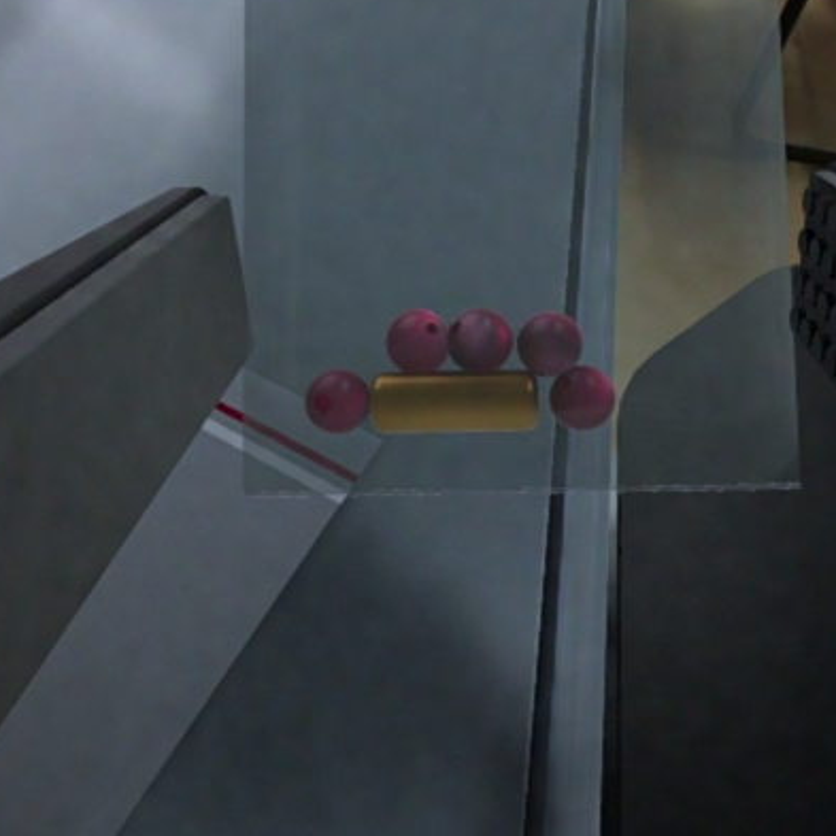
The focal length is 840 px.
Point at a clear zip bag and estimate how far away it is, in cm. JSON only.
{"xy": [532, 130], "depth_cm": 9.2}
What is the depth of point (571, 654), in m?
0.134
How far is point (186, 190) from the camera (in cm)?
9.7
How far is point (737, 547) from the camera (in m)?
0.414
